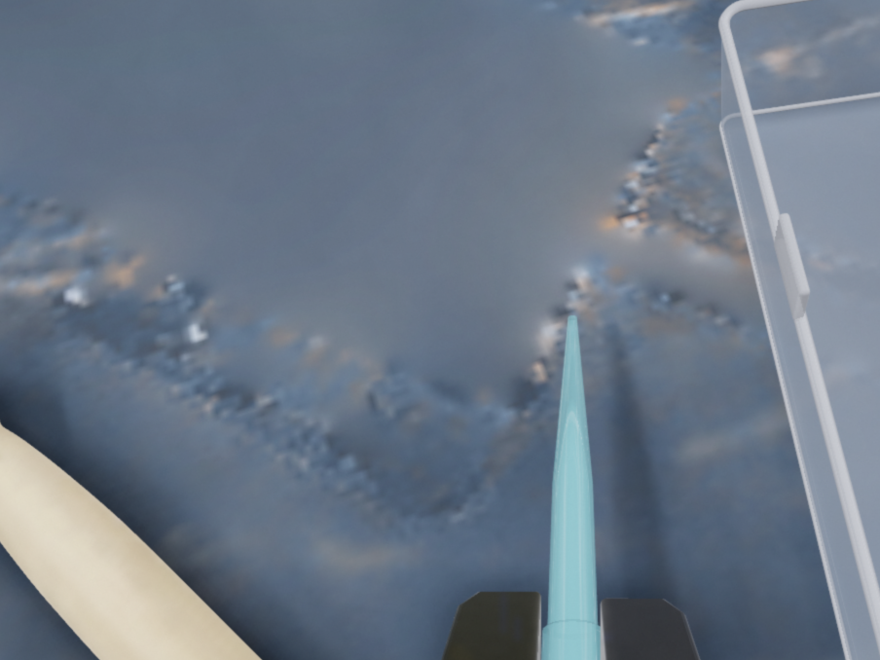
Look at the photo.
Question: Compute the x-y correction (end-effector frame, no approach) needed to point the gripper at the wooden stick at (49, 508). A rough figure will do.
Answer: Left: 8 cm / up: 2 cm.

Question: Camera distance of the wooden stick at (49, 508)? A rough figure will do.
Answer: About 13 cm.

